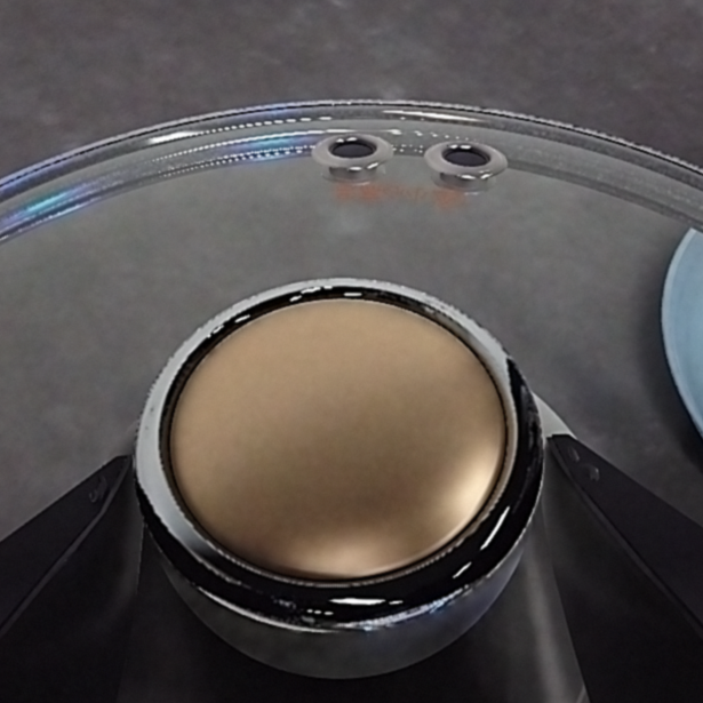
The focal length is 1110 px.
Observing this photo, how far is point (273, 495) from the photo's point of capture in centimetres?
11.6

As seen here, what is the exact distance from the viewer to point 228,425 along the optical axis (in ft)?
0.398

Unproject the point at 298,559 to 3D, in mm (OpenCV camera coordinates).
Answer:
(-5, 21, 113)

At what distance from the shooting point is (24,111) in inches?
20.70

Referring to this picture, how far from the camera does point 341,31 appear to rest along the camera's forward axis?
21.99 inches

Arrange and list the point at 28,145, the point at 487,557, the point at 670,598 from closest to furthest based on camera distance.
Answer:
the point at 670,598
the point at 487,557
the point at 28,145

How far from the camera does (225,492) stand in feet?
0.384

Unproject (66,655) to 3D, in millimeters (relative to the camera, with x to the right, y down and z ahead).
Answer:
(-26, 28, 106)

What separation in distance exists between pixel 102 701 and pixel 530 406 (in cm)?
5.4

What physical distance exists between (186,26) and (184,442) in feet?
1.577

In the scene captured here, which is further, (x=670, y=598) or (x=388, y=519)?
(x=388, y=519)

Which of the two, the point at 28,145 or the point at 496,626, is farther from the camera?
the point at 28,145

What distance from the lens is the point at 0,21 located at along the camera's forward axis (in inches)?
22.41

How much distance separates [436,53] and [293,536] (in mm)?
467

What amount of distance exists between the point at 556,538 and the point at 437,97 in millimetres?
424

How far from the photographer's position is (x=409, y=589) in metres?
0.111

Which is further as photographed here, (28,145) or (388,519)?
(28,145)

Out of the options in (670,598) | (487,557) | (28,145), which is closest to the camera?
(670,598)

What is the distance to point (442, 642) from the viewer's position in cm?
12.1

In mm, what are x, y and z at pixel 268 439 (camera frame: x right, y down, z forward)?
(-9, 9, 119)

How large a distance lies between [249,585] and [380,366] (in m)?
0.028

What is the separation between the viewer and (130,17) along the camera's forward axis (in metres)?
0.569
